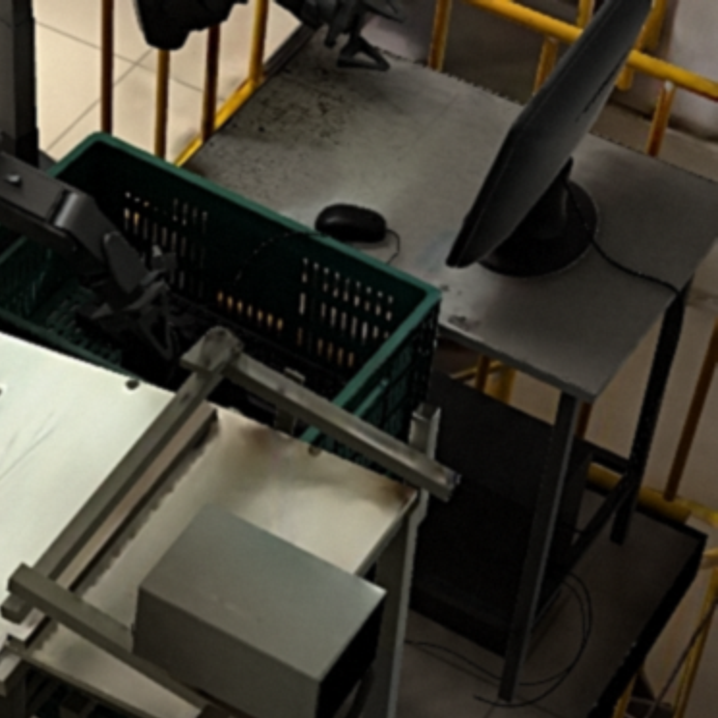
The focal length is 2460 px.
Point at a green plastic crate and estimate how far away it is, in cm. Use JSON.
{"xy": [226, 249], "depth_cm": 358.5}
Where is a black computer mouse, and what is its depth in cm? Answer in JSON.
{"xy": [363, 228], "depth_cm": 358.1}
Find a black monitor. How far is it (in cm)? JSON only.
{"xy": [527, 232], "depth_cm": 358.3}
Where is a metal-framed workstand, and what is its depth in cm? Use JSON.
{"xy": [118, 591], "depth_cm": 290.8}
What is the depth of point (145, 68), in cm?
509.1
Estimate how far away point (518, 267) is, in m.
3.546
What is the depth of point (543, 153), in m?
3.283
